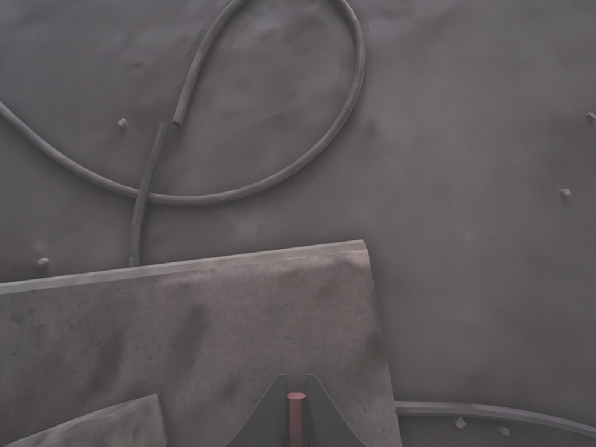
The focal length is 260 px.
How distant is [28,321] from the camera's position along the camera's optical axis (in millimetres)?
103

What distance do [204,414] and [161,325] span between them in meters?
0.036

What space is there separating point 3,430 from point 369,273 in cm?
14.5

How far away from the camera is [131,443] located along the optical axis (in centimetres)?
7.9

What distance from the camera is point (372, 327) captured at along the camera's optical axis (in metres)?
0.100

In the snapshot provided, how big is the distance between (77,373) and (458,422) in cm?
15.1

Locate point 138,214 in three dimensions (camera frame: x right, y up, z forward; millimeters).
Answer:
(-79, 4, 129)

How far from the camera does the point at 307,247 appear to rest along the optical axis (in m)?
0.113

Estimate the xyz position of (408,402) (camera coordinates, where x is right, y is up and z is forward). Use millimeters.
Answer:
(46, -74, 108)

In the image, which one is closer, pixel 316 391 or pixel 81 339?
pixel 316 391

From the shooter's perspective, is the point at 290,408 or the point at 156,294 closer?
the point at 290,408

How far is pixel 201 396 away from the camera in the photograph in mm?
95

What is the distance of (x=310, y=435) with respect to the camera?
0.198ft

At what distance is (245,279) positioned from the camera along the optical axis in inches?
4.16

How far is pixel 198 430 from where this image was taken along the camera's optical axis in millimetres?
92

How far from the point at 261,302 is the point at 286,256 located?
21 millimetres

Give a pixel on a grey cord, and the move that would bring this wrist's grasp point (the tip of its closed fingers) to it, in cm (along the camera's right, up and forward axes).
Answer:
(437,410), offset (5.7, -2.1, 2.1)
